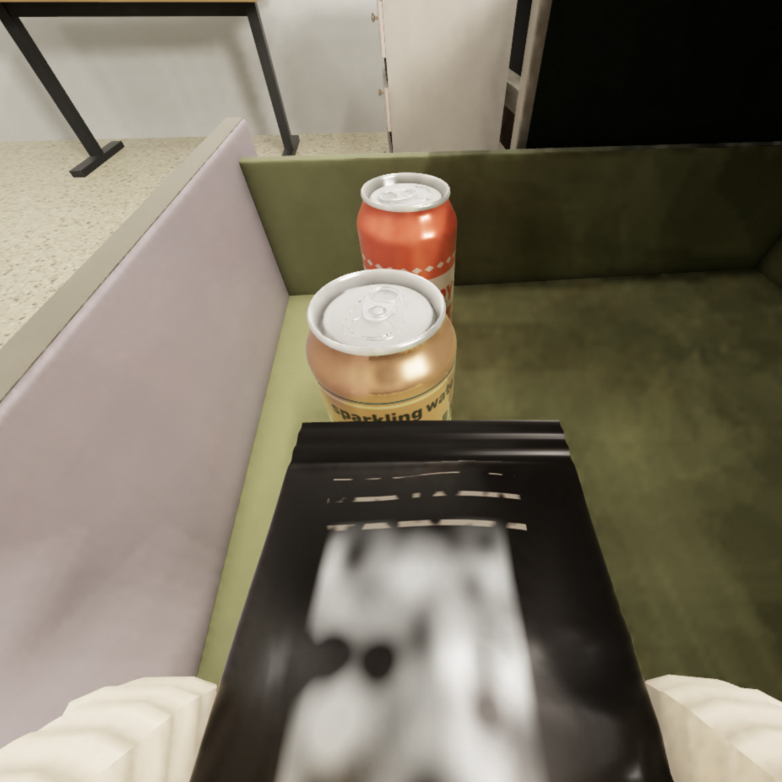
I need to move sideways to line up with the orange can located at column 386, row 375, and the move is 0.017m left.
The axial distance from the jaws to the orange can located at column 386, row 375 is 0.058m.
